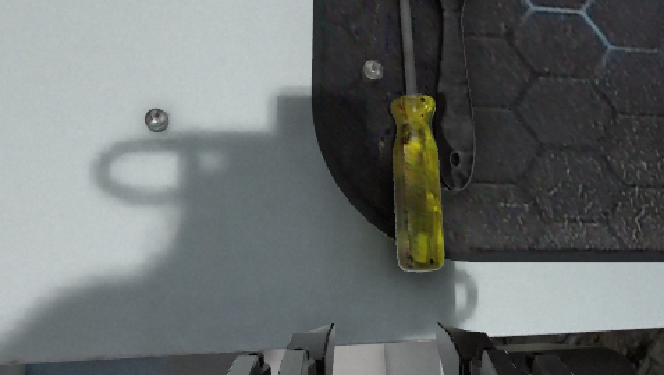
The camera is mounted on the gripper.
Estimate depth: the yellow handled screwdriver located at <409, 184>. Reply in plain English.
Looks like 28 cm.
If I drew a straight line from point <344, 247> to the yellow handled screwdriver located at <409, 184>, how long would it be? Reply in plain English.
Looks like 5 cm.
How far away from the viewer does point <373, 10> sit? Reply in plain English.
It's 32 cm away.
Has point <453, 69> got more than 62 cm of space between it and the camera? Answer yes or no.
No
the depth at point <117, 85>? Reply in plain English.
Its depth is about 29 cm.
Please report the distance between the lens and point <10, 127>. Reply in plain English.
28 cm or so.
